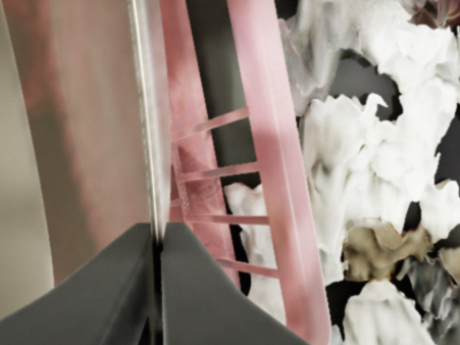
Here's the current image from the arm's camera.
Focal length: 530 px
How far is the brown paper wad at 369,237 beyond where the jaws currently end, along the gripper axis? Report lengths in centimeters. 21.5
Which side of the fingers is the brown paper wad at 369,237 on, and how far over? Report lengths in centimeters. 12.2 to the right
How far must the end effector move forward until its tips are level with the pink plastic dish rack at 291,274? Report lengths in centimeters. 11.4
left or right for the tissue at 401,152 right
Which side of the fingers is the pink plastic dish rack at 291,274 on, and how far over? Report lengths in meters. 0.049 to the right
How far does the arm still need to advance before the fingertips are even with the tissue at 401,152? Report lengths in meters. 0.244
